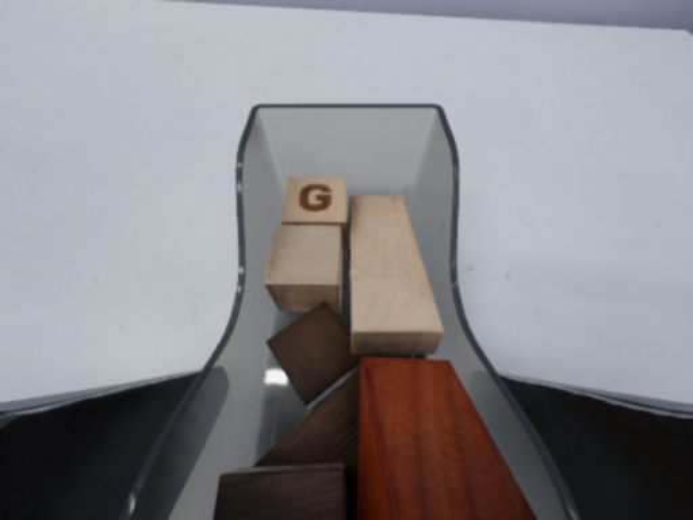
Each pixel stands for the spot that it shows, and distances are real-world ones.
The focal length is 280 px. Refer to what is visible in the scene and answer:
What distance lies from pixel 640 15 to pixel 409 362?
0.515 m

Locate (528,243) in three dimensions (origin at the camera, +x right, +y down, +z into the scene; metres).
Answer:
(0.105, -0.010, 0.161)

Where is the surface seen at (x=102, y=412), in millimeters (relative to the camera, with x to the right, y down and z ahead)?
(-46, 28, 52)

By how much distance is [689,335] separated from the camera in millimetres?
133

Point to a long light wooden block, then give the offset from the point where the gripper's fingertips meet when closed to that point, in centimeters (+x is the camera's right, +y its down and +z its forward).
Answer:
(385, 286), offset (1.4, -2.6, 0.6)

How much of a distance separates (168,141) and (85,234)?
9.0cm

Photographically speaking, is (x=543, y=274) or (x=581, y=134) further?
(x=581, y=134)

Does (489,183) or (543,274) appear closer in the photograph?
(543,274)

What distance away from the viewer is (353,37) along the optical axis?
1.016 ft

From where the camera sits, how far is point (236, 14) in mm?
345

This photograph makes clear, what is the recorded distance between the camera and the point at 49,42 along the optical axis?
302mm

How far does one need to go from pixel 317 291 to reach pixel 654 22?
0.524 meters

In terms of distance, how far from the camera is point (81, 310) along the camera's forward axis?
0.139 m

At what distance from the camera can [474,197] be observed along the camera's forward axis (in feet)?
0.592

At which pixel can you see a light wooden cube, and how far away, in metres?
(313, 276), 0.111 metres

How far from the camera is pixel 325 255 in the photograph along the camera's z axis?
0.117 metres

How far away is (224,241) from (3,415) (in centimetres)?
12.8

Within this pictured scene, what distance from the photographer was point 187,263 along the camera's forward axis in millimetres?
154

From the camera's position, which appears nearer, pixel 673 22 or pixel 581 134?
pixel 581 134
